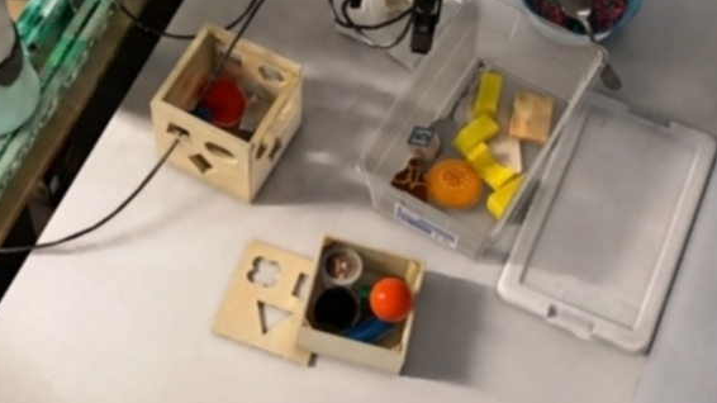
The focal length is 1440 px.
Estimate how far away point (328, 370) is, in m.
1.76
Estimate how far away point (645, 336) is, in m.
1.78
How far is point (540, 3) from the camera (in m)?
2.00
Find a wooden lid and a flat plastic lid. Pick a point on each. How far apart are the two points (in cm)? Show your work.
Wooden lid: pixel (238, 304), depth ≈ 179.4 cm
Flat plastic lid: pixel (579, 202), depth ≈ 187.4 cm
Gap in the image plane ≈ 45.6 cm
Depth gap = 187.4 − 179.4 = 8.0 cm
Total distance = √(gap in the image plane² + depth gap²) = √(45.6² + 8.0²) = 46.3 cm
